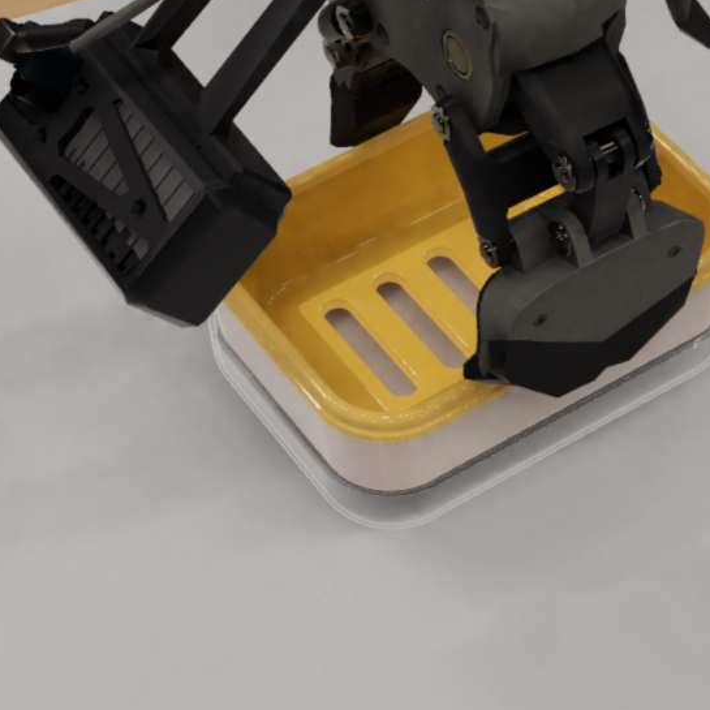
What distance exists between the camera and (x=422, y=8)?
0.55 metres

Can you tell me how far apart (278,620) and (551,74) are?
0.17 meters

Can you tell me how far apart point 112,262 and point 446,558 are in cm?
16.3

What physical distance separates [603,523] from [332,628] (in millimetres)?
80

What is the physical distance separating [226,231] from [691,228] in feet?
0.44

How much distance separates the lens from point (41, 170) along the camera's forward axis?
1.674ft

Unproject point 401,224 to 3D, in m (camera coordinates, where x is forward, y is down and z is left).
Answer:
(0.660, -0.036, -0.013)

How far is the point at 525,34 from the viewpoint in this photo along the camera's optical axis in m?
0.52

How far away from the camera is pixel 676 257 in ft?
1.89

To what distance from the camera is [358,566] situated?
61.8 centimetres

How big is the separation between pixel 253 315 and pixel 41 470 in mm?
82

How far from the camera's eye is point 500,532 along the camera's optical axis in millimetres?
624

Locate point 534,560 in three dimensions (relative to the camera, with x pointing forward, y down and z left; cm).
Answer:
(61.7, 5.5, -4.8)

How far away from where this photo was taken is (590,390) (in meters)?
0.62

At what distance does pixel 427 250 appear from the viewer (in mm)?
653

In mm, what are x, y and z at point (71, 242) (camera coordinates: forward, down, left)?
(700, -33, 85)

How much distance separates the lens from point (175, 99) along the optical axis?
0.50 m
